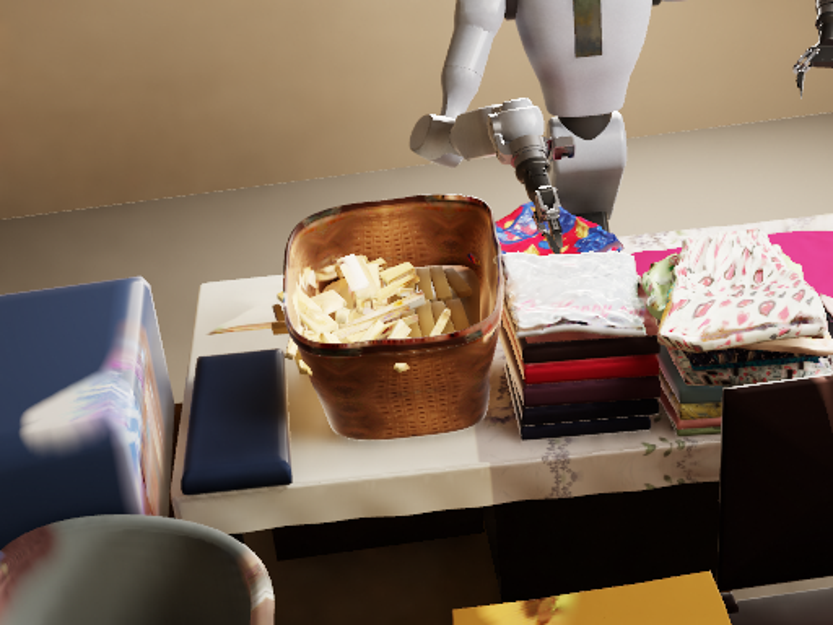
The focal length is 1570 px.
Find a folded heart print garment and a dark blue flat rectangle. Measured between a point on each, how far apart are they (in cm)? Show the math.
Folded heart print garment: at (741, 308), depth ≈ 263.5 cm
Dark blue flat rectangle: at (235, 443), depth ≈ 280.7 cm
Offset across the image ≈ 90.0 cm
Depth offset = 280.7 - 263.5 = 17.2 cm
Total distance = √(offset across the image² + depth offset²) = √(90.0² + 17.2²) = 91.6 cm
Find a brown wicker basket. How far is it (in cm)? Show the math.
Location: (459, 384)
Opposite edges: (286, 328), (502, 308)
Size in the image = √((502 - 286)² + (328 - 308)²) = 217 px
True size ≈ 38.0 cm
Distance from the camera = focal length × true size / size in the image = 1570 × 38.0 / 217 = 274.9 cm
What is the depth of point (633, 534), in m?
3.415
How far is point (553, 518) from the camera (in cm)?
337.0
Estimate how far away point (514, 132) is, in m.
3.005
